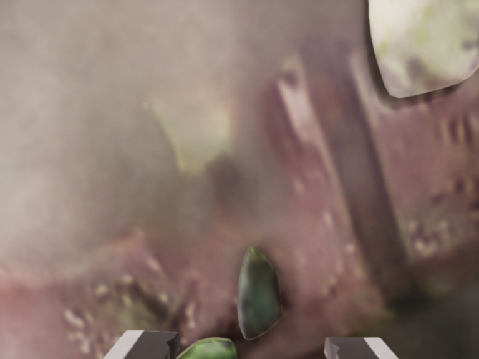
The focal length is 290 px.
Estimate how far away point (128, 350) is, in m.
0.071
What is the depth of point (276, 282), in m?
0.145
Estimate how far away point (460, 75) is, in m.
0.129
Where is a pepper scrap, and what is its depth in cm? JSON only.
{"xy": [256, 293], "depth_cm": 14.5}
